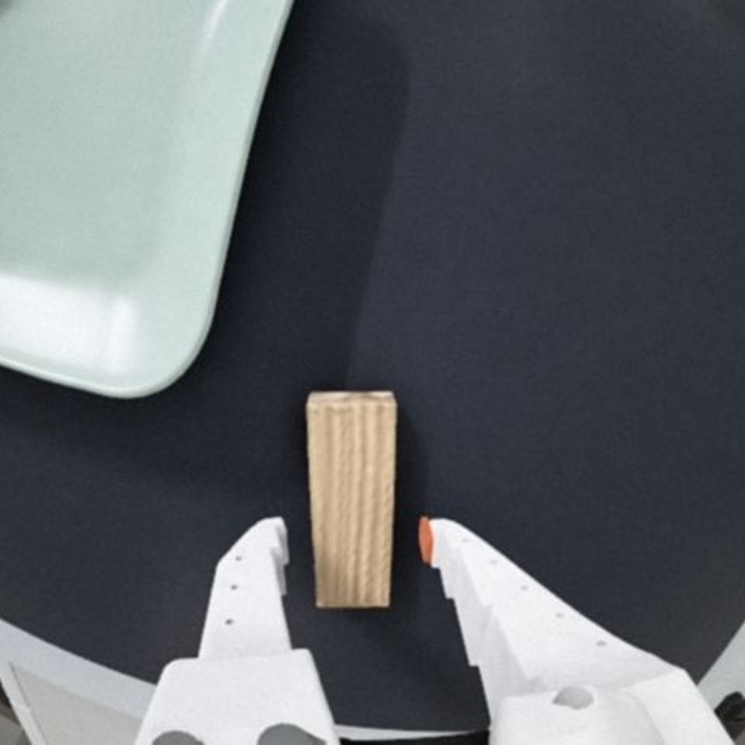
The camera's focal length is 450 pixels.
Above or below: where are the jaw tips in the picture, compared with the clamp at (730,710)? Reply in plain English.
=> The jaw tips appear above the clamp at (730,710) in the picture.
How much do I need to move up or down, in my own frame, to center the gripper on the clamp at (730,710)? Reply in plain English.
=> Looks like 19.5 centimetres down.
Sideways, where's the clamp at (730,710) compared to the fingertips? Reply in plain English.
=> Around 24.9 centimetres to the right.
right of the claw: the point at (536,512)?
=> yes
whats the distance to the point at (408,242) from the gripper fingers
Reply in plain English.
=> Looks like 7.2 centimetres.
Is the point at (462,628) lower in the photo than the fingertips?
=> Yes.
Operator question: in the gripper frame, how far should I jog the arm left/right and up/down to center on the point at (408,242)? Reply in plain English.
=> It's 1.1 centimetres to the right and 6.9 centimetres up in the gripper's frame.
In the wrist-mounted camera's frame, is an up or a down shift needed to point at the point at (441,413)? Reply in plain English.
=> Head up to aim at the point at (441,413).
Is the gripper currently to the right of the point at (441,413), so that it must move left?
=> no
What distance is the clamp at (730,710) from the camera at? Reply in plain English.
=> Roughly 16.2 centimetres from the viewpoint.
